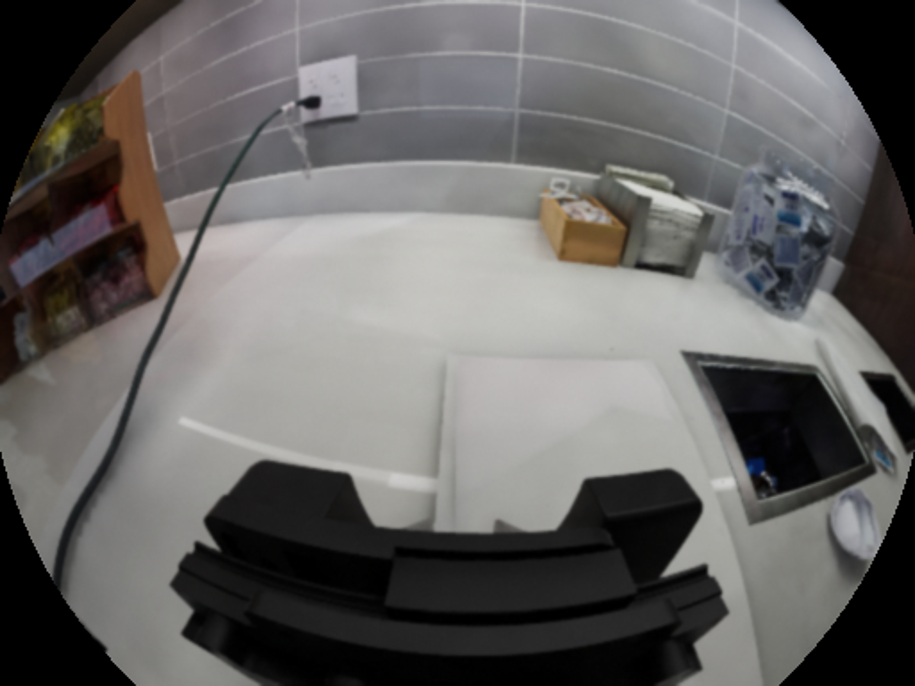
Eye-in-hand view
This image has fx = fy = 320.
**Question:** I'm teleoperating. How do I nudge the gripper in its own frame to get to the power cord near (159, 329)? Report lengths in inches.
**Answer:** left 11.7 in; up 2.9 in; forward 3.8 in

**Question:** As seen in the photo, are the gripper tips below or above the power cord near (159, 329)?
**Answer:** below

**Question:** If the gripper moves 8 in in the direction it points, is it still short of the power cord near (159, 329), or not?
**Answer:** no

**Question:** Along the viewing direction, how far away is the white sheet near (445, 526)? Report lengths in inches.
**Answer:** 6.1 in

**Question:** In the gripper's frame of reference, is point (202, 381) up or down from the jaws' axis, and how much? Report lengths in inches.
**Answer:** up 0.9 in

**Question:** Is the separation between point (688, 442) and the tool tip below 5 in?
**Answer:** no

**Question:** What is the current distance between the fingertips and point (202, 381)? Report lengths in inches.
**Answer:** 10.3 in

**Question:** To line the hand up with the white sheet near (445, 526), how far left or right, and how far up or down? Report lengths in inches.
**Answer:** left 0.4 in; down 0.5 in

